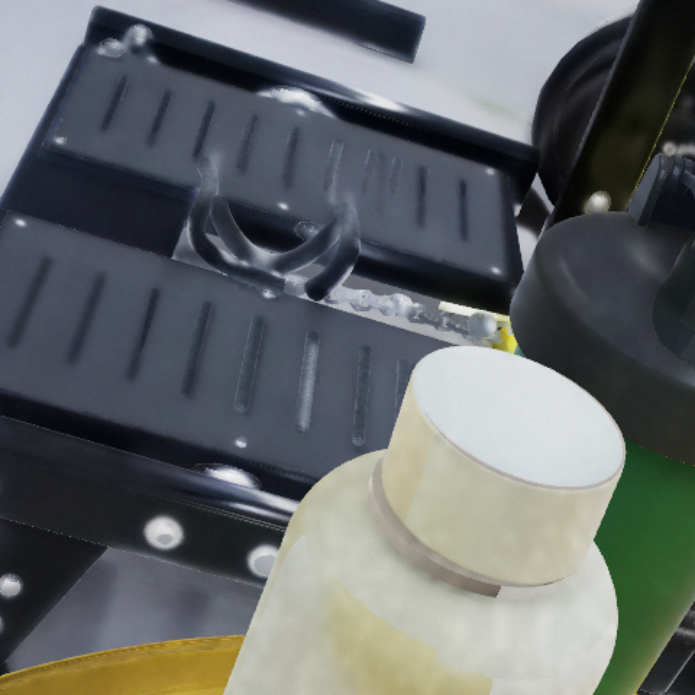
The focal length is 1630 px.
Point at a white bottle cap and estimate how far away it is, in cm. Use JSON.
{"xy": [491, 479], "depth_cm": 29.1}
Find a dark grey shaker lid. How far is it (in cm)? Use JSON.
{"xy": [671, 342], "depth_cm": 41.6}
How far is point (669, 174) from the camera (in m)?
0.457
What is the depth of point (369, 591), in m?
0.303
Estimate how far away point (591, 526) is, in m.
0.305
